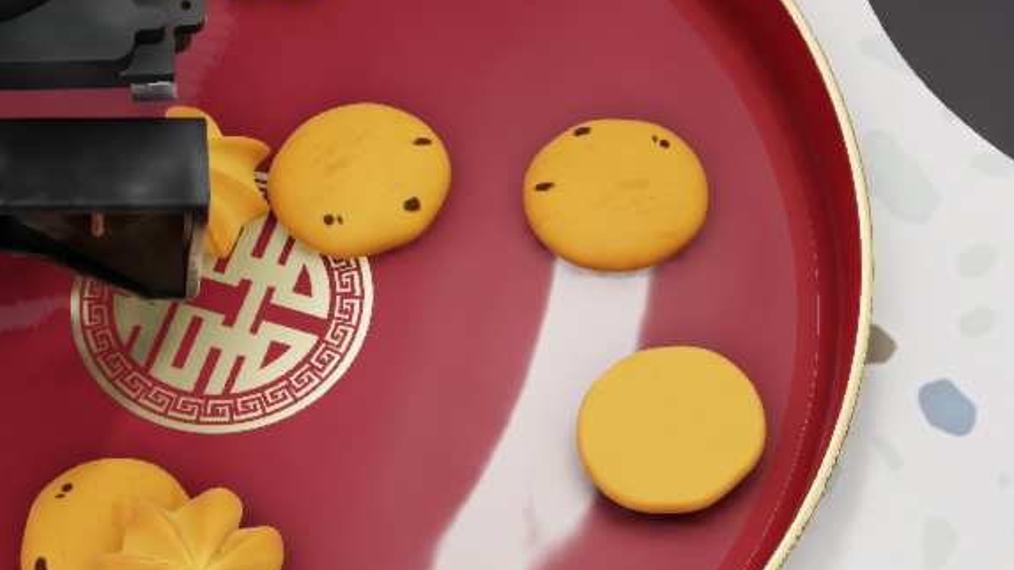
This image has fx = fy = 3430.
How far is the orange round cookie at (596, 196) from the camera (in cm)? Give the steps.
Physical span ≈ 4.3 cm
Edge pixels: (524, 196), (707, 196)
Apparent span = 707 - 524 = 183 px
Depth = focal length * physical span / apparent span = 3430 * 4.3 / 183 = 80.6 cm
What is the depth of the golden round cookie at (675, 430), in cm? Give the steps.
Physical span ≈ 4.2 cm
Edge pixels: (577, 430), (765, 430)
Apparent span = 765 - 577 = 188 px
Depth = focal length * physical span / apparent span = 3430 * 4.2 / 188 = 76.6 cm
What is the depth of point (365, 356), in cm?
79.8
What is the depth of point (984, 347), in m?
0.80
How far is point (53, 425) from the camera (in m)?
0.79
